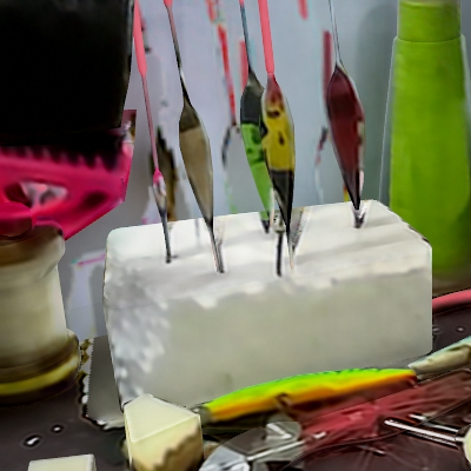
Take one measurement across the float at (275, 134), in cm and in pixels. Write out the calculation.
Actual size ~ 1.5 cm
Edge pixels: (260, 135), (294, 133)
Apparent size = sqrt((294 - 260)**2 + (135 - 133)**2) = 34 px
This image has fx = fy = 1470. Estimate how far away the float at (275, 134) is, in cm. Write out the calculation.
Distance = focal length * actual size / apparent size = 1470 * 1.5 / 34 = 64.9 cm
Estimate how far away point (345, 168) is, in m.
0.69
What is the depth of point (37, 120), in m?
0.64
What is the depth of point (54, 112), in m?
0.64
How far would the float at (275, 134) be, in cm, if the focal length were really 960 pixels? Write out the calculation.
Distance = focal length * actual size / apparent size = 960 * 1.5 / 34 = 42.4 cm
